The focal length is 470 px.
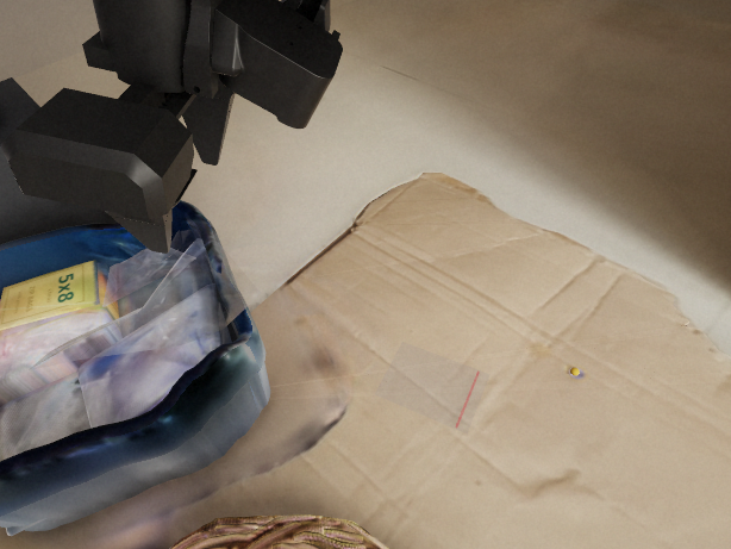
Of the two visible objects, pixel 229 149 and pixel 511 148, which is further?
pixel 229 149

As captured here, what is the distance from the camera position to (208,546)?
28.7cm

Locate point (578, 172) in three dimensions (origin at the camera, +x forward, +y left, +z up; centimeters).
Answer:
(54.7, -24.4, 11.8)

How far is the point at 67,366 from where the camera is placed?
38.2cm

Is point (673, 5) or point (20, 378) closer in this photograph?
point (20, 378)

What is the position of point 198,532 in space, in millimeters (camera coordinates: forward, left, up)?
(289, 102, -158)

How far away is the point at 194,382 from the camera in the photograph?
28.2 cm

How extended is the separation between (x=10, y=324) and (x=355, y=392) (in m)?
0.282

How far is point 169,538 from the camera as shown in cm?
33.2

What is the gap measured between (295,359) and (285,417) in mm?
53

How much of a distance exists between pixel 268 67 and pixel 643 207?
17.40 inches

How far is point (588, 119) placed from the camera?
611 mm

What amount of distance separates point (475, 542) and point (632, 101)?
584 millimetres

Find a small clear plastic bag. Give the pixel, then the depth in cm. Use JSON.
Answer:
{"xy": [410, 382], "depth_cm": 38.7}

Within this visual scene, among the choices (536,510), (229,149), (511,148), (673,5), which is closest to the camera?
(536,510)

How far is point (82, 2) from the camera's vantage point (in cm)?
110.7

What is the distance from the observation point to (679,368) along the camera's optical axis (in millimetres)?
377

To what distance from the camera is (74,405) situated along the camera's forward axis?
0.368 metres
